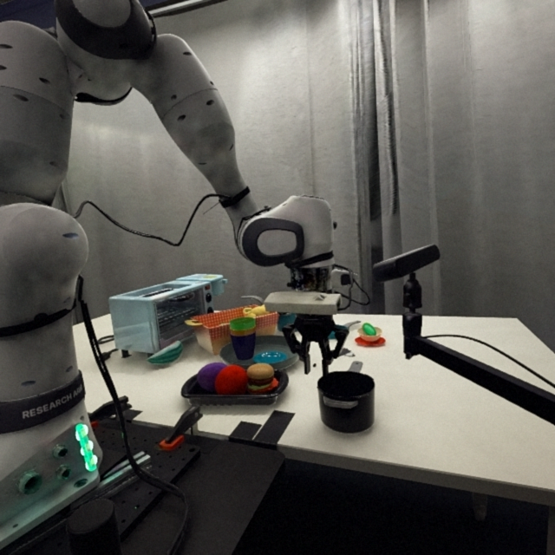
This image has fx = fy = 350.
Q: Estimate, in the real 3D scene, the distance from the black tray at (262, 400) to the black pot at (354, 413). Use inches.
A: 8.8 inches
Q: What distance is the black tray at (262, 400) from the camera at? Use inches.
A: 30.6 inches
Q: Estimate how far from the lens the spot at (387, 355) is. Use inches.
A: 40.2 inches
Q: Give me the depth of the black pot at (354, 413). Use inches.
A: 25.3 inches
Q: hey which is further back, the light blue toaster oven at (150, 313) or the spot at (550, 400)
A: the light blue toaster oven at (150, 313)
